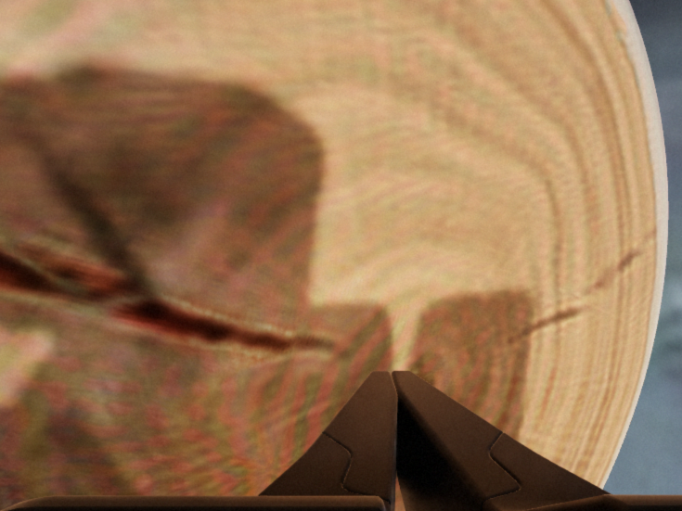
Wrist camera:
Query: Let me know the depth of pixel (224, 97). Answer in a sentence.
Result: The distance between the lens and pixel (224, 97) is 9.8 cm.
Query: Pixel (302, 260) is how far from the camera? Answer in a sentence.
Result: The scene depth at pixel (302, 260) is 11.5 cm.
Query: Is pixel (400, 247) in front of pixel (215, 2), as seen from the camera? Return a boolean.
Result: false
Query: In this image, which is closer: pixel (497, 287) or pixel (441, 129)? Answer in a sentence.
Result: Of pixel (497, 287) and pixel (441, 129), the lower depth value goes to pixel (441, 129).
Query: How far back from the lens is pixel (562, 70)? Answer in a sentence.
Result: Seen from the camera, pixel (562, 70) lies at a depth of 13.9 cm.
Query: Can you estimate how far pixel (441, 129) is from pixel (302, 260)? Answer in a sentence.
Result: The 3D distance between pixel (302, 260) and pixel (441, 129) comes to 4.9 cm.
